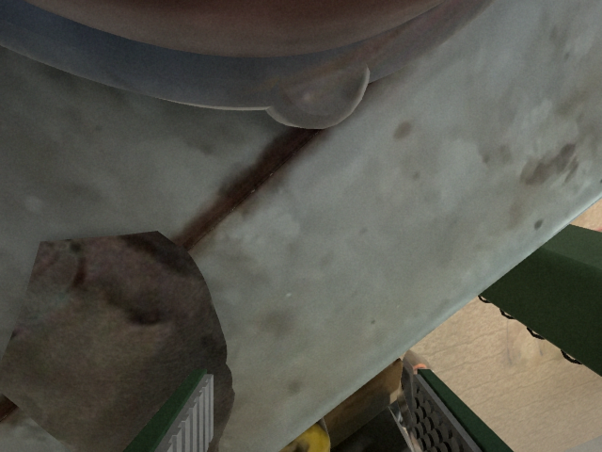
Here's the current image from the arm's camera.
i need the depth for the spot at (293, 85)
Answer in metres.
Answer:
0.064 metres
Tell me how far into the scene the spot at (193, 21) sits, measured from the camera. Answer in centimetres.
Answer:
3.6 centimetres
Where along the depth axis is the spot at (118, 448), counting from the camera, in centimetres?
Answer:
14.7 centimetres
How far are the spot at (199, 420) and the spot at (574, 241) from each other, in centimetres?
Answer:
53.2 centimetres
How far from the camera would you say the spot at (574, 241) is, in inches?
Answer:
13.7 inches
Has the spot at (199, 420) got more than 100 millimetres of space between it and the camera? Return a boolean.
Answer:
false
